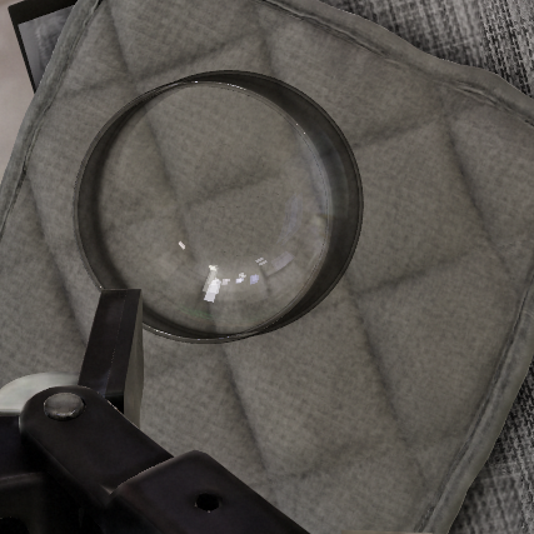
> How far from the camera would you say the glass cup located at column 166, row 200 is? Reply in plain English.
Maybe 32.7 cm.
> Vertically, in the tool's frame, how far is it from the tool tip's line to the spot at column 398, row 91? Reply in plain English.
Approximately 1.0 cm up.
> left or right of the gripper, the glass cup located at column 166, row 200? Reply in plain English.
Should be left.
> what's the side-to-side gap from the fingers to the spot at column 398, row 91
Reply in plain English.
From here, 5.0 cm right.
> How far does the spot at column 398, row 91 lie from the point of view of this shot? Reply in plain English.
About 32.3 cm.
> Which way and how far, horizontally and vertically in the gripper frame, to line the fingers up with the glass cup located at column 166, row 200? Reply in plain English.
The gripper should go 3.6 cm left and 3.0 cm down.
